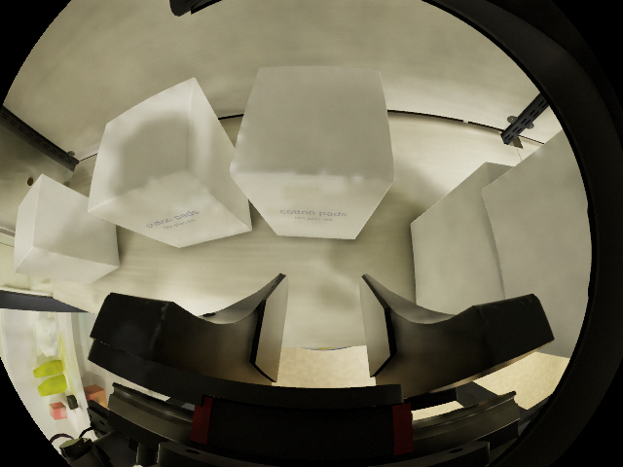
The spot at pixel <509, 275> — depth (inches)? Round it. -> 3
Estimate depth: the white box at pixel <299, 171>. Give it in inches. Round it. -> 4
How do the spot at pixel <376, 341> and the spot at pixel <277, 200> compare, which is closer to the camera? -> spot at pixel <376, 341>
how far the white box at pixel <299, 171> from the spot at pixel <209, 260>
Give it in inches. Round it. -> 7
Find the distance between the spot at pixel <223, 423> and the camera. Give it in inches. Round it. -> 1
